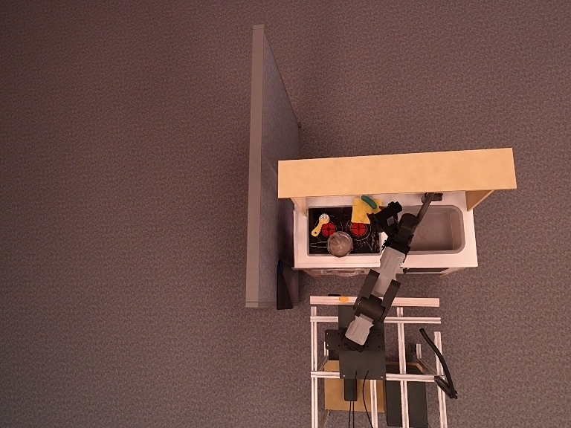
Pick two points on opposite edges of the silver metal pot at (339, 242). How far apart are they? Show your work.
Real size ≈ 8.4 cm
Edges: (328, 251), (337, 231)
Size in the image = √((337 − 328)² + (251 − 231)²) = 22 px
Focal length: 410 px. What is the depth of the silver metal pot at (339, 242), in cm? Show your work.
Depth = focal length × real size / size in the image = 410 × 8.4 / 22 = 156.5 cm
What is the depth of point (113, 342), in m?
2.313
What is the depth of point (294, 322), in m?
2.159
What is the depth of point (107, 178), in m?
2.543
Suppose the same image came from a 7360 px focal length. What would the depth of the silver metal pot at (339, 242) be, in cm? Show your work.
Depth = focal length × real size / size in the image = 7360 × 8.4 / 22 = 2810.2 cm
